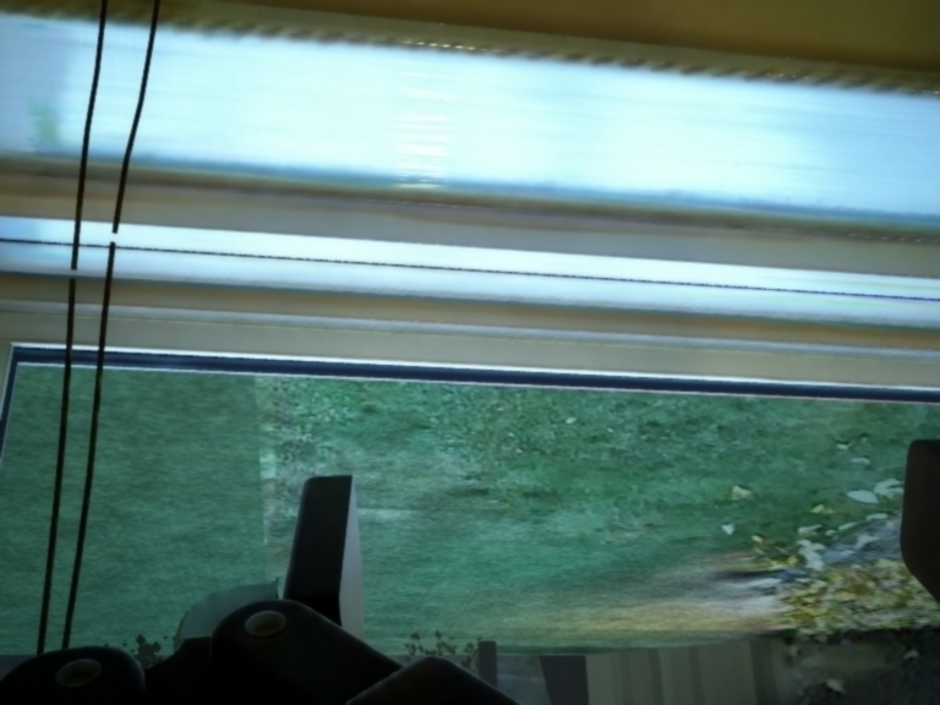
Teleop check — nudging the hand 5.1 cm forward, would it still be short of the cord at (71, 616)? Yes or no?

yes

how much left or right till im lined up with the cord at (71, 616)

left: 11.8 cm

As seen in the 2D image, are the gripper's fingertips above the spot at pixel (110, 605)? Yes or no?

yes

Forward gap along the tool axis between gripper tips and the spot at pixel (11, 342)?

25.7 cm

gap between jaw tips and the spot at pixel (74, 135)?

27.3 cm

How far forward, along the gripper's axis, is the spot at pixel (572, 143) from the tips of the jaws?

22.5 cm

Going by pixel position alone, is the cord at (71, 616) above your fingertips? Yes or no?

no

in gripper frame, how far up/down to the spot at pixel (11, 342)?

down: 5.3 cm

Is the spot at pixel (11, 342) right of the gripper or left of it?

left

